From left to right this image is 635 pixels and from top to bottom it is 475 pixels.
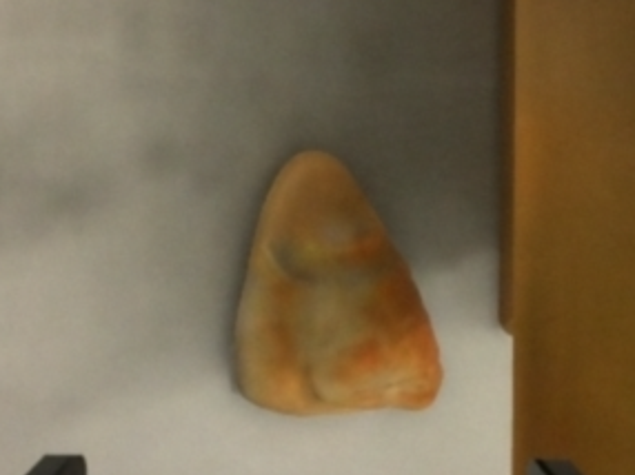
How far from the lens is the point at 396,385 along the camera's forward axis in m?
0.358

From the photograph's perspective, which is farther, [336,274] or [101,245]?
[336,274]

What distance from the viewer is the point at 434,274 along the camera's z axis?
1.302 ft

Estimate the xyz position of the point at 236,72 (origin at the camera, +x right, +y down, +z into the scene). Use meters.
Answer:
(-0.034, -0.069, 0.312)

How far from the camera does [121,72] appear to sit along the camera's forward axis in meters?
0.285

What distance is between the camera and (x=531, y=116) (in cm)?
18.8

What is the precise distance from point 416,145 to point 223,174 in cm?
10.8

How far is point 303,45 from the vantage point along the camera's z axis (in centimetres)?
32.8

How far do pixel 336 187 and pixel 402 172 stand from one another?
0.212ft

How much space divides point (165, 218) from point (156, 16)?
80 millimetres

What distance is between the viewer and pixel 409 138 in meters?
0.371

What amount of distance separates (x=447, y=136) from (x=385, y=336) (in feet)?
0.373

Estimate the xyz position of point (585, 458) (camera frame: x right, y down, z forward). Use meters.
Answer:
(0.070, 0.058, 0.193)

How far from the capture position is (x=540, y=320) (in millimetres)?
198

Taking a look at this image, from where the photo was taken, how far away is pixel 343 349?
325 millimetres

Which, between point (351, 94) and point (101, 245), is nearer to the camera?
point (101, 245)

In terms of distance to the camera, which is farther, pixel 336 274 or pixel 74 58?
pixel 336 274
